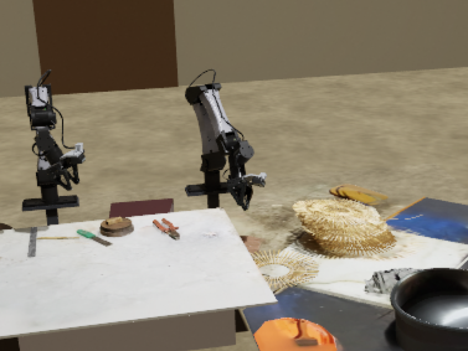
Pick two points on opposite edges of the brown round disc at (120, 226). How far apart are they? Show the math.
Real size ≈ 11.7 cm
Edges: (99, 226), (133, 226)
Size in pixels = 133 − 99 = 34 px
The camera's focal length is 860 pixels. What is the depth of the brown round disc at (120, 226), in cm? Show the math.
Distance = focal length × real size / size in pixels = 860 × 11.7 / 34 = 295.9 cm
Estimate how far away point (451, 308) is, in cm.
268.1
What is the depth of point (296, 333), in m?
2.60
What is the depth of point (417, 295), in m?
2.71
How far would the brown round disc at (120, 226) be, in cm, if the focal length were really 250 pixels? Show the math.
Distance = focal length × real size / size in pixels = 250 × 11.7 / 34 = 86.0 cm
